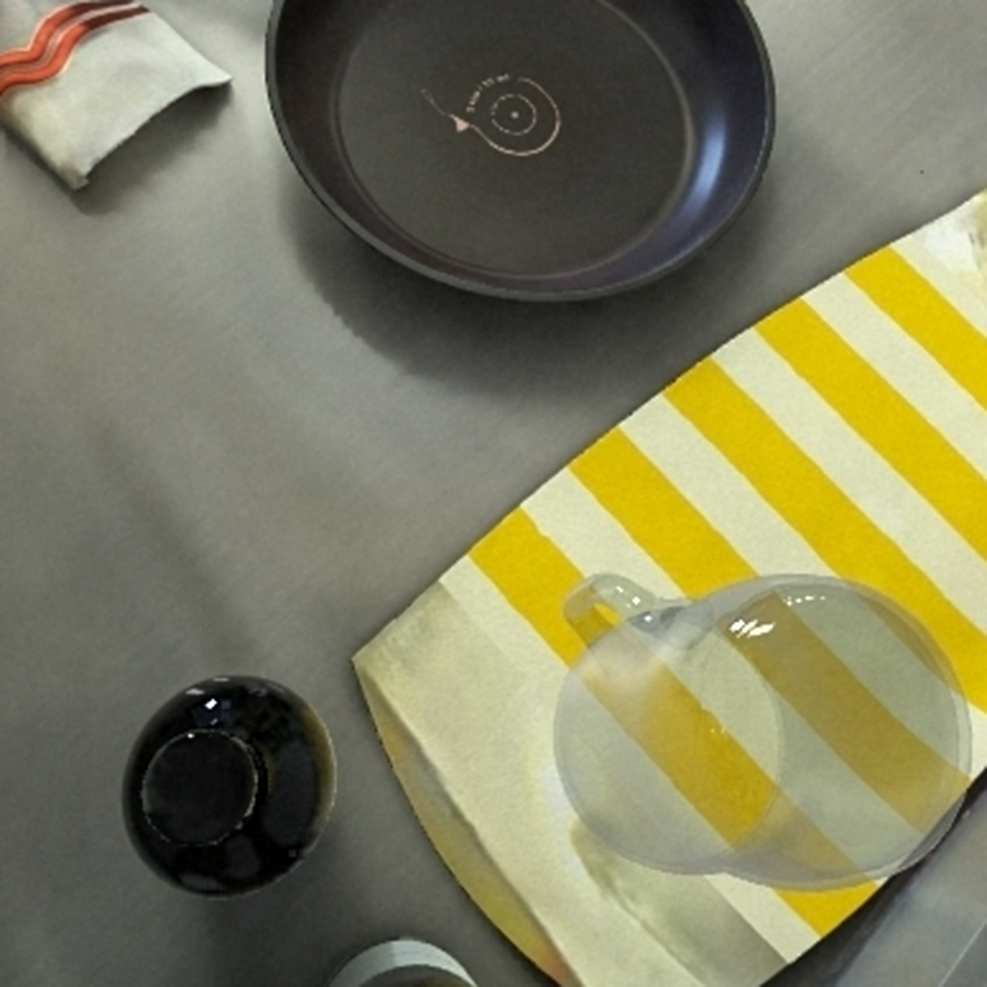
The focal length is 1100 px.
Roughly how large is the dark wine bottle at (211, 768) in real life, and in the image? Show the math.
Physical size ≈ 7.1 cm
Edges: (154, 711), (303, 860)
Apparent size = √((303 − 154)² + (860 − 711)²) = 211 px
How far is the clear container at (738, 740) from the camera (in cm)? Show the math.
Physical size ≈ 10.9 cm
Edges: (762, 577), (762, 884)
Apparent size = 884 − 577 = 307 px
Depth = focal length × physical size / apparent size = 1100 × 10.9 / 307 = 39.1 cm
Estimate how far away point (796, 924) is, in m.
0.56
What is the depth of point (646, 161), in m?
0.72
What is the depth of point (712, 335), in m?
0.69
